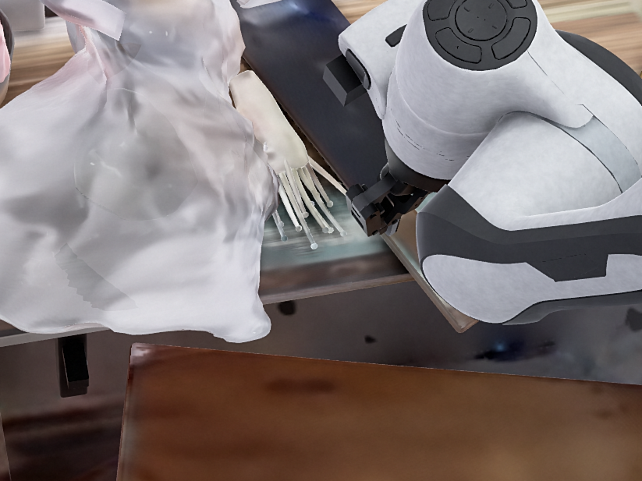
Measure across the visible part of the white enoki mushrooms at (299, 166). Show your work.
True size: about 14.1 cm
Endpoints: (252, 71), (332, 232)
Apparent size = sqrt((332 - 252)^2 + (232 - 71)^2) = 180 px
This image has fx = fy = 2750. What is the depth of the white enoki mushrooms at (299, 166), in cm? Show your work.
Distance = focal length * true size / apparent size = 2750 * 14.1 / 180 = 215.4 cm
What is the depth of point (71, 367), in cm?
255.9
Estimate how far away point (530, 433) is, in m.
2.326
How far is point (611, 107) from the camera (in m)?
1.700
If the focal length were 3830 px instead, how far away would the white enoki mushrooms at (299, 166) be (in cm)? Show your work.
Distance = focal length * true size / apparent size = 3830 * 14.1 / 180 = 300.0 cm
